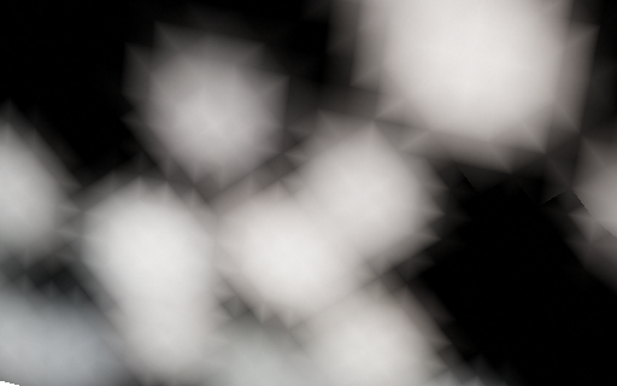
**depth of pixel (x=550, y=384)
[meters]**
1.97

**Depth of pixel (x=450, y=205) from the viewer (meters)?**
1.92

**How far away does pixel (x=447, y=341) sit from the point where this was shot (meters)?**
1.97

